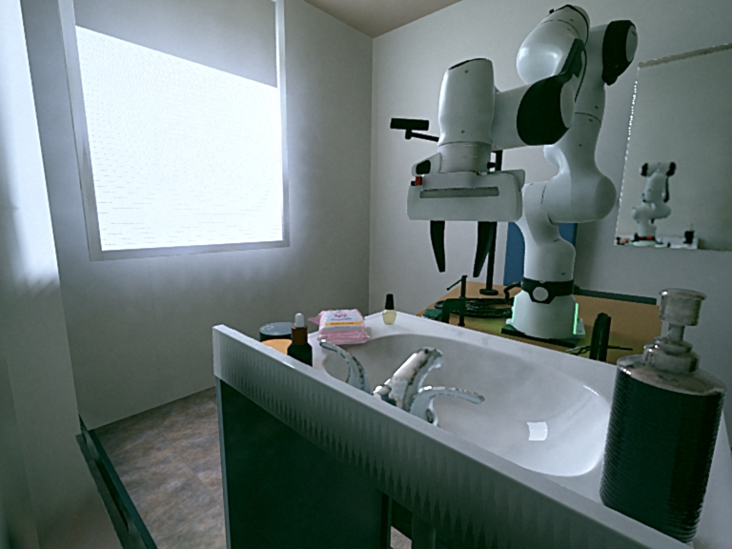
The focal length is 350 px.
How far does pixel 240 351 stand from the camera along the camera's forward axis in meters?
0.513

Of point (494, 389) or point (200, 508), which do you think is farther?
point (200, 508)

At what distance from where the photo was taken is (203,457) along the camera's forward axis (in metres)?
1.562

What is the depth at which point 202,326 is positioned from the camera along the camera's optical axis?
82.34 inches

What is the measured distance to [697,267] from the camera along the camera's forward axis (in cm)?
168.1

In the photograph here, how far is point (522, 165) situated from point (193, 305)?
2.156 metres

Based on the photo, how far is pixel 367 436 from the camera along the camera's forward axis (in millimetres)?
350

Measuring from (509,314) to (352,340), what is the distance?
1.775ft

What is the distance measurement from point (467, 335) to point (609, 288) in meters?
1.644

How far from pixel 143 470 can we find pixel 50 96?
163.4cm

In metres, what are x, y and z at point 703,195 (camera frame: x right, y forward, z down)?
(1.575, 1.629, -0.367)

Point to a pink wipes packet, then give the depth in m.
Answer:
[353, 333], 0.664 m

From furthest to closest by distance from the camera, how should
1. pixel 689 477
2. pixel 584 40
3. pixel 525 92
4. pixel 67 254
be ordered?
pixel 67 254, pixel 584 40, pixel 525 92, pixel 689 477

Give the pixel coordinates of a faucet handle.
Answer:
(356, 373)

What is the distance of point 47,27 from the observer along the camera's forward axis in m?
1.453

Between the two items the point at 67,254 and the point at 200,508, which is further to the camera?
the point at 67,254

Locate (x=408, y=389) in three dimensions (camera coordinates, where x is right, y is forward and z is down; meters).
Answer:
(0.051, 0.423, 0.139)

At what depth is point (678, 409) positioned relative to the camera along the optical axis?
0.239 m

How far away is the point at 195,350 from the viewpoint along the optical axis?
208.0 centimetres
